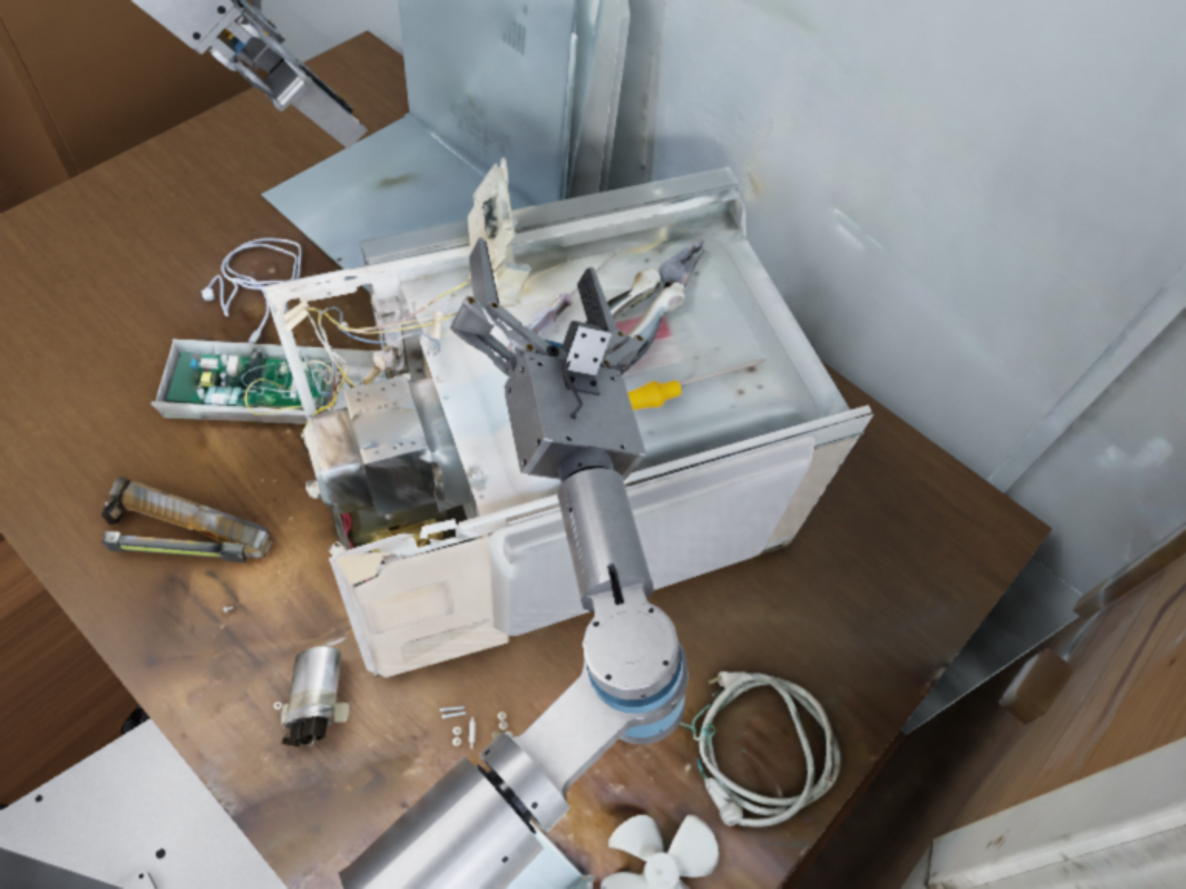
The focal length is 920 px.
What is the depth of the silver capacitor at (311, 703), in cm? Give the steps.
Physical span ≈ 9.1 cm
Edges: (303, 651), (317, 740)
Span in the image = √((317 - 303)² + (740 - 651)²) = 90 px
Distance from the camera = focal length · physical span / span in the image = 920 · 9.1 / 90 = 93.0 cm
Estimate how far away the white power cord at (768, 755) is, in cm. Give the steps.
Physical span ≈ 15.1 cm
Edges: (734, 673), (792, 814)
Span in the image = √((792 - 734)² + (814 - 673)²) = 152 px
Distance from the camera = focal length · physical span / span in the image = 920 · 15.1 / 152 = 91.4 cm
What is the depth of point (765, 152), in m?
1.12
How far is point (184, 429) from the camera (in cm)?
111.2
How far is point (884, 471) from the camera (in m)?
1.17
